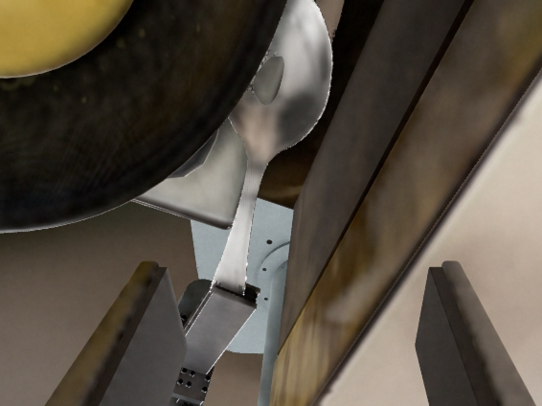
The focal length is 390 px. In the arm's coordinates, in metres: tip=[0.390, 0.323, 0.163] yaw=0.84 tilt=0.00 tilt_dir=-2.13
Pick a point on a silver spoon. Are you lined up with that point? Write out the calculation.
Silver spoon: at (297, 101)
Where the gripper would land: (315, 71)
Error right in the picture ≈ -0.007 m
Error up in the picture ≈ 0.015 m (measured parallel to the ground, though from here the point appears below the landing spot)
Picture right, in the arm's axes = (cos(yaw), sin(yaw)) = (cos(0.84), sin(0.84)) = (0.667, 0.745)
Picture up, in the arm's axes = (-sin(yaw), cos(yaw)) = (-0.745, 0.667)
Move = error right × picture right + error up × picture up = -0.007 × (0.667, 0.745) + 0.015 × (-0.745, 0.667) = (-0.016, 0.005) m
New position = tip + move = (0.390, 0.323) + (-0.016, 0.005) = (0.374, 0.328) m
Length of the move = √((-0.016)² + 0.005²) = 0.017 m
Lined up (within 0.02 m)? 0.017 < 0.02, so yes
